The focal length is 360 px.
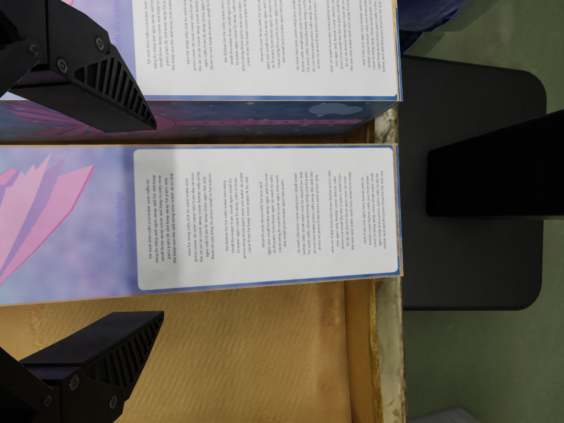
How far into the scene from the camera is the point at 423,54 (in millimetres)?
1023

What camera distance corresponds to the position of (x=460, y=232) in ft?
2.708

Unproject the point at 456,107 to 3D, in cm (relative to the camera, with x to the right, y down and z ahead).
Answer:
(39.9, -23.8, 82.9)

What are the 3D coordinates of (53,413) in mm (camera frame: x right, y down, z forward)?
(-67, 59, 107)

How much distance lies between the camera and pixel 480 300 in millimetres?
831

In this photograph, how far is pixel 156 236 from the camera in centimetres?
20.5

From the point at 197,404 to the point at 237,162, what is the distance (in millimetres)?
213

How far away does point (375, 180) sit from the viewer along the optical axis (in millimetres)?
229

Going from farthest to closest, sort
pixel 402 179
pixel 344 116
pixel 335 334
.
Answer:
1. pixel 402 179
2. pixel 335 334
3. pixel 344 116

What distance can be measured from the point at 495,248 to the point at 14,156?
0.916 metres

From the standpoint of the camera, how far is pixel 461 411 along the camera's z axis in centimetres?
112.9

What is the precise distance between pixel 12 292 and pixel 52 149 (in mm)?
78

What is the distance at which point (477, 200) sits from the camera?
650 millimetres

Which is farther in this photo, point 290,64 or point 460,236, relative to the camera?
point 460,236

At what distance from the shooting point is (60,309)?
0.284 metres

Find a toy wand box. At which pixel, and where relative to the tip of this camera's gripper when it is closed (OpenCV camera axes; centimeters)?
(257,226), offset (5.9, 0.4, 1.3)

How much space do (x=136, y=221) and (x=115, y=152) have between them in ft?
0.130

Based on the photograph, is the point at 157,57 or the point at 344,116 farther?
the point at 344,116
